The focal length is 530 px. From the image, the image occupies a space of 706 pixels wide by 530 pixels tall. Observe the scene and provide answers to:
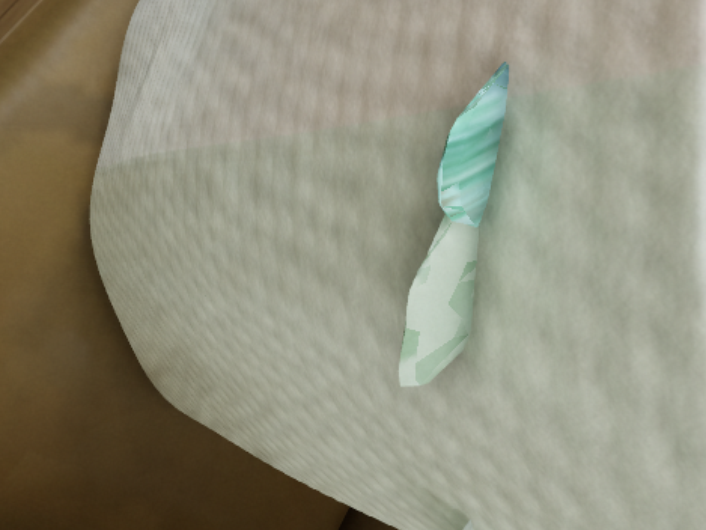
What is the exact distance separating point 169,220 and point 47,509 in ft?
0.86

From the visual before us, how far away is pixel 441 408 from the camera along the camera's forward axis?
119 millimetres

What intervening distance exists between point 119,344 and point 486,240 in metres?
0.32

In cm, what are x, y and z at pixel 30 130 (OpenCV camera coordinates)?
(-19.1, -8.0, 31.2)

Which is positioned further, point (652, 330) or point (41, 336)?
point (41, 336)

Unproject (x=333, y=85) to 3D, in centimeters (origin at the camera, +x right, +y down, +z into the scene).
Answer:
(-0.5, -4.4, 13.0)

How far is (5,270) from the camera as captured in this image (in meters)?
0.31

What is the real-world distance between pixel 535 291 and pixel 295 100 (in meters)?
0.09

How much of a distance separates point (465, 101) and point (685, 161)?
1.54 inches

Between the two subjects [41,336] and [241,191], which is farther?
[41,336]

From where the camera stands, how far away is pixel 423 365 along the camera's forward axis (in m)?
0.10

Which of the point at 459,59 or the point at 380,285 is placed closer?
the point at 459,59

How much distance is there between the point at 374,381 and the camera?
135mm

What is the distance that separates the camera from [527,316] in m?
0.09

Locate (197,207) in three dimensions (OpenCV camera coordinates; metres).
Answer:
(-0.053, -0.020, 0.180)

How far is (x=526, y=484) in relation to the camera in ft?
0.36

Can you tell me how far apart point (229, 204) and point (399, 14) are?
7.8cm

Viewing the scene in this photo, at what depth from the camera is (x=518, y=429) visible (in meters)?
0.10

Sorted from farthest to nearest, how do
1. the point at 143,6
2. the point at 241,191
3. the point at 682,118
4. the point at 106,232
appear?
the point at 143,6
the point at 106,232
the point at 241,191
the point at 682,118

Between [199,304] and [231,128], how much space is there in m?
0.07

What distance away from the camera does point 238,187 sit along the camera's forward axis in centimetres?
16.2

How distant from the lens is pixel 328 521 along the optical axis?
1.759 ft

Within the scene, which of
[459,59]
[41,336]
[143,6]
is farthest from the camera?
[41,336]
